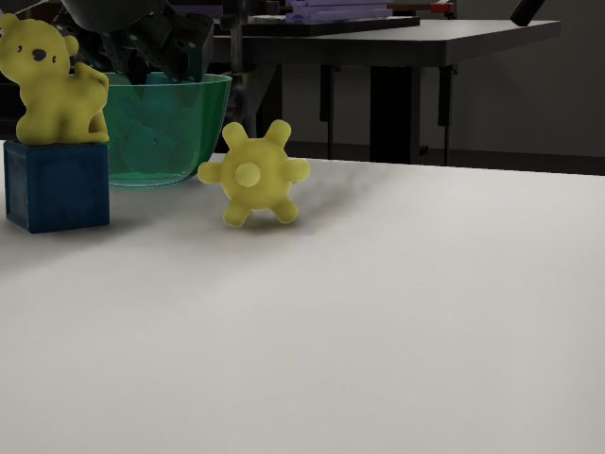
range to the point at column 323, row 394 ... 44 cm
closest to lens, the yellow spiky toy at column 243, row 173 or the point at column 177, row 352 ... The point at column 177, row 352
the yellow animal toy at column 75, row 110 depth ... 74 cm
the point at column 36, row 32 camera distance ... 72 cm
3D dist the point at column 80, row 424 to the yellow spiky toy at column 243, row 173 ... 34 cm
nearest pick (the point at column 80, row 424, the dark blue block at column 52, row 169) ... The point at column 80, row 424
